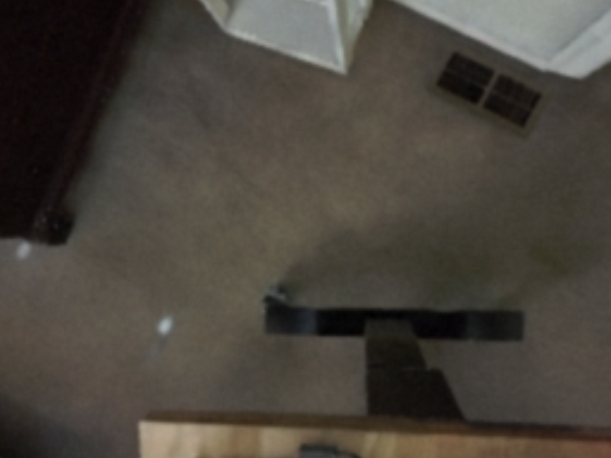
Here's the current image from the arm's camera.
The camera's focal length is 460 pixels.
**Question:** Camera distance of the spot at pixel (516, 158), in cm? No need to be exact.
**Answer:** Relative to the camera, the spot at pixel (516, 158) sits at a depth of 114 centimetres.

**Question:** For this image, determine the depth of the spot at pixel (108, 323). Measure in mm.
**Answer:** The camera is separated from the spot at pixel (108, 323) by 1342 millimetres.

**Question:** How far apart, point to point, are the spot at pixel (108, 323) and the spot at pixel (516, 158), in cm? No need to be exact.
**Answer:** From the spot at pixel (108, 323) to the spot at pixel (516, 158) it is 120 centimetres.

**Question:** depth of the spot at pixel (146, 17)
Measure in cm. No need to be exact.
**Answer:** The spot at pixel (146, 17) lies at roughly 128 centimetres from the camera.

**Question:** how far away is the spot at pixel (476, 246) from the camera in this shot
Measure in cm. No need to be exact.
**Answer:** The spot at pixel (476, 246) has a depth from the camera of 117 centimetres.

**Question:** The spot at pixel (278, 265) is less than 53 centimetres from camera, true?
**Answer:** No.

